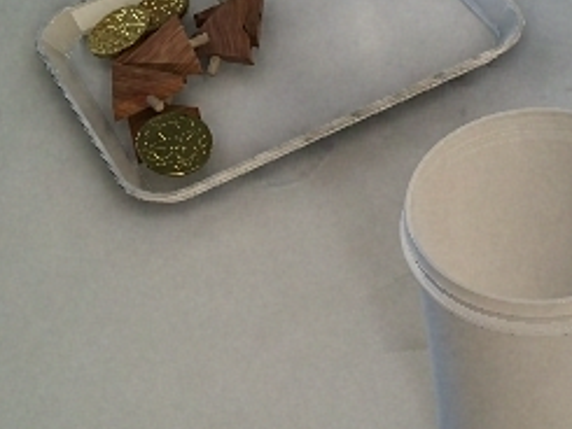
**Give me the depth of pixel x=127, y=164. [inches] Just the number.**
30.8

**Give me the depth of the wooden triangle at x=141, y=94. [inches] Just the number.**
31.3

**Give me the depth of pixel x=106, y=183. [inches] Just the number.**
30.9

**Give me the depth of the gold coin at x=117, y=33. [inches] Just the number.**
33.3

